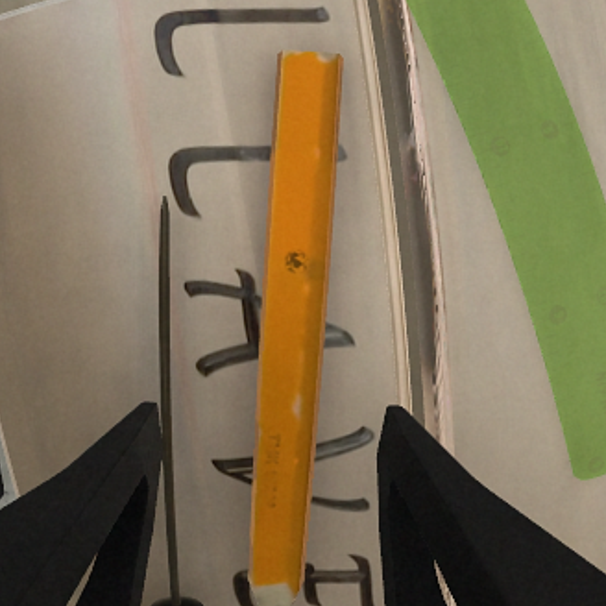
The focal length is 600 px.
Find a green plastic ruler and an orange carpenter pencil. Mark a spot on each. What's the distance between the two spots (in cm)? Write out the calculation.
Green plastic ruler: pixel (582, 335), depth ≈ 15.9 cm
Orange carpenter pencil: pixel (278, 588), depth ≈ 17.0 cm
Difference in the image plane ≈ 11.6 cm
Depth difference = 17.0 - 15.9 = 1.1 cm
Distance = √(difference in the image plane² + depth difference²) = √(11.6² + 1.1²) = 11.7 cm
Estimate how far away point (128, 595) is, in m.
0.097
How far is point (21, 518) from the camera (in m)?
0.069
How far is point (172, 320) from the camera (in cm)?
16.1
